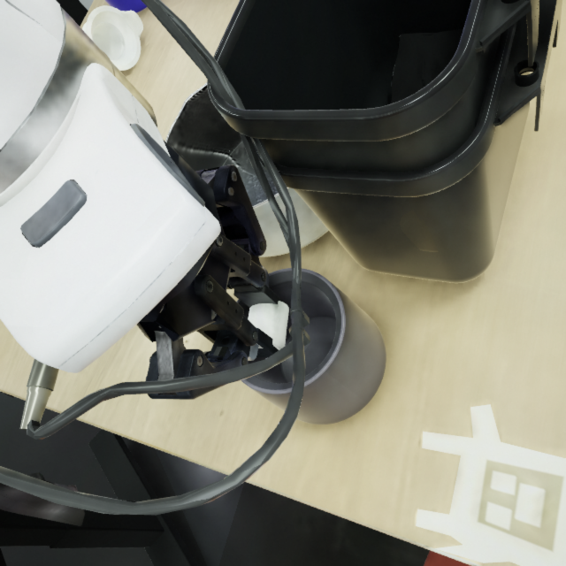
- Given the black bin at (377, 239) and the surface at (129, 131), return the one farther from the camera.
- The more distant is the black bin at (377, 239).
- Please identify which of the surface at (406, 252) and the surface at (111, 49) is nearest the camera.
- The surface at (406, 252).
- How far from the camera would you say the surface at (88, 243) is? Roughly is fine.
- It's roughly 0.14 m from the lens.
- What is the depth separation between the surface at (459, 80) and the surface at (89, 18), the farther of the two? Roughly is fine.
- 0.44 m, approximately.
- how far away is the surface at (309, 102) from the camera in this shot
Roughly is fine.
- Approximately 0.33 m.
